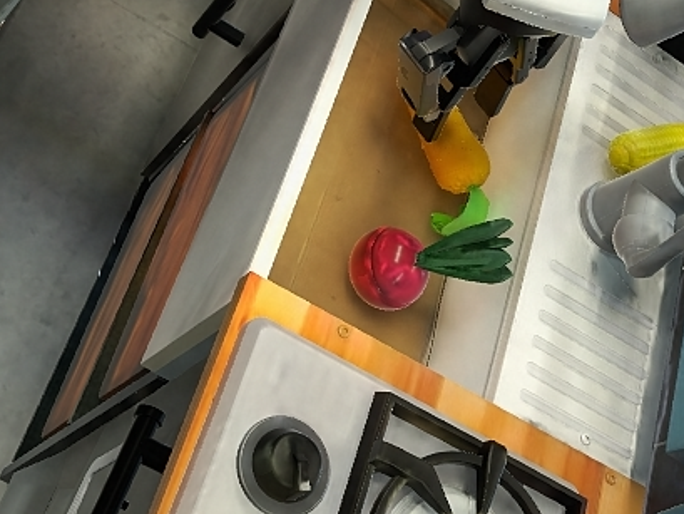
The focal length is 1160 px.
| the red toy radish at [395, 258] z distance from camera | 28.1 inches |
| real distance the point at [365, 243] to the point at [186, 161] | 14.0 inches |
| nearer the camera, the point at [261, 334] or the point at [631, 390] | The point at [261, 334] |
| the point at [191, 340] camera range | 26.9 inches |
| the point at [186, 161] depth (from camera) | 40.9 inches |
